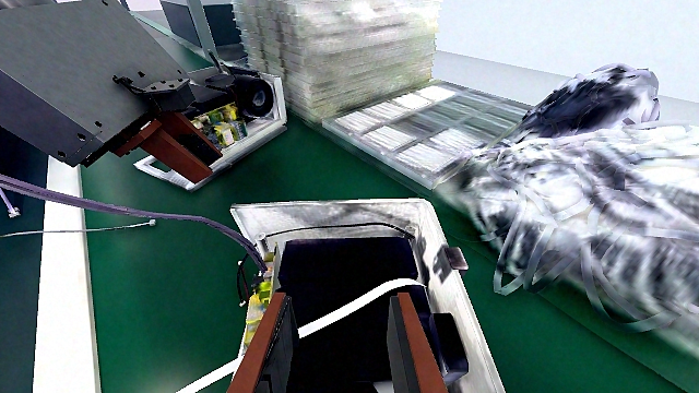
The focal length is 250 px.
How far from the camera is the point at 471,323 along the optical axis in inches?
5.53

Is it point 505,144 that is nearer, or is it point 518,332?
point 518,332

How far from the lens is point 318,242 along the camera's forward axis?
0.733 ft

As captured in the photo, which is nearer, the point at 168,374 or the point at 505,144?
the point at 168,374

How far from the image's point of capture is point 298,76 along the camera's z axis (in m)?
0.549

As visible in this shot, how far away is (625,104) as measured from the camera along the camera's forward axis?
408mm

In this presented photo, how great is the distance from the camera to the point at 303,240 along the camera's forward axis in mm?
225

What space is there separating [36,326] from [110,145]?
0.224m

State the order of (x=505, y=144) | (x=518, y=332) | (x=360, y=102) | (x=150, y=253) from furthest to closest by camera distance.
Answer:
(x=360, y=102)
(x=505, y=144)
(x=150, y=253)
(x=518, y=332)

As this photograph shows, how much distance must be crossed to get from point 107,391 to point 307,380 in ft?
0.693

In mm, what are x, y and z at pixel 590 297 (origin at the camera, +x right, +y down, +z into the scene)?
(236, 99, 243)

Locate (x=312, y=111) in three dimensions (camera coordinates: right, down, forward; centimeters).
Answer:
(-8.4, -19.4, 56.7)

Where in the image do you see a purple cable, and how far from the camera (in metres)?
(73, 201), 0.141 metres

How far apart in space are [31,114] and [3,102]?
0.49 inches

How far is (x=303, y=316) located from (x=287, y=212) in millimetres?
93

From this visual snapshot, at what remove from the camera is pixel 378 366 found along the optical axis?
0.148m

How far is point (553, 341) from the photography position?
247 millimetres

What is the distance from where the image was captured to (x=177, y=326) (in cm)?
25.6

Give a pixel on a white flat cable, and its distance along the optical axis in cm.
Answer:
(377, 292), 16.2 cm
